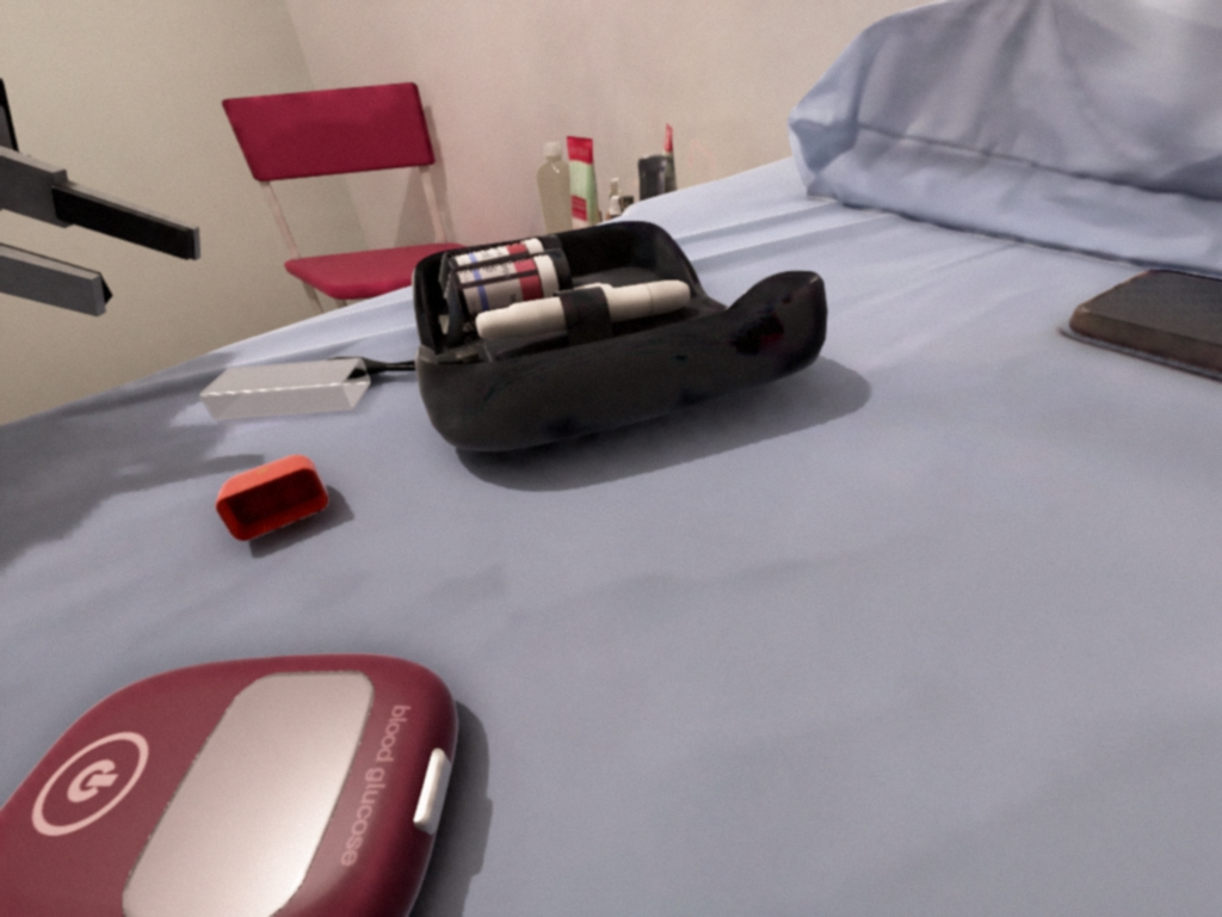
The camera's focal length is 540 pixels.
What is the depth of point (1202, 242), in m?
0.282
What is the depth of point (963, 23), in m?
0.338
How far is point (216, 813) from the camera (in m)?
0.090
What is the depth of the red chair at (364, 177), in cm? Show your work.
Real size ≈ 49.5 cm
Edges: (269, 208), (434, 155)
Size in the image = sqrt((434 - 269)^2 + (208 - 155)^2) = 173 px
Distance from the camera = focal length * real size / size in the image = 540 * 49.5 / 173 = 154.5 cm
